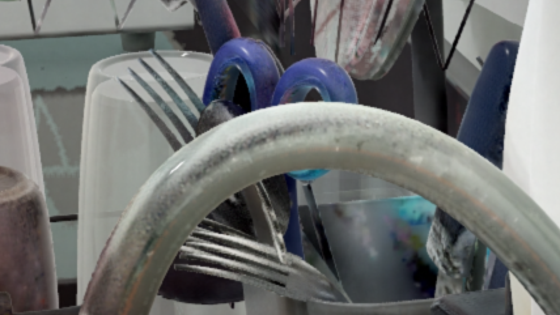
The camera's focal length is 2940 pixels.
Q: What margin of depth does the spot at pixel [17, 16] have over the black dish rack at [423, 34]?
A: 17.9 inches
Q: Report the depth value at the spot at pixel [359, 63].
A: 47.2 inches
Q: What's the z-distance of the spot at pixel [288, 116] from the camera?
A: 26.8 inches
Q: Is the spot at pixel [479, 258] more in the foreground than the spot at pixel [127, 29]? True or false?
A: true
Q: camera to the spot at pixel [281, 204] distance pls
A: 40.3 inches
Q: If I'm looking through this camera, how far away is the spot at pixel [30, 269]?
A: 45.1 inches
Q: So how far is the spot at pixel [127, 29] from the black dish rack at [423, 34]?
A: 19.5 inches
